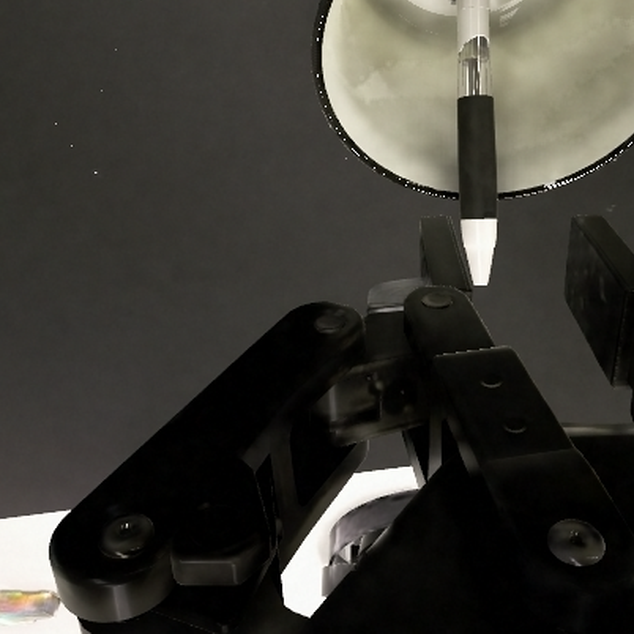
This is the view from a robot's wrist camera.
How far to the left or right of where the gripper is pointing is the spot at (x=19, y=131) in centimeters? Answer in a sentence.
Answer:
The side-to-side move that centers the gripper on the spot at (x=19, y=131) is 17.5cm to the left.
Please estimate how far the spot at (x=19, y=131) lies ahead of the gripper tips along its pointing axis. I need it in centimeters. Answer in a sentence.
Answer:
The forward offset of the spot at (x=19, y=131) from the gripper's fingertips along the gripper's axis is 14.4cm.
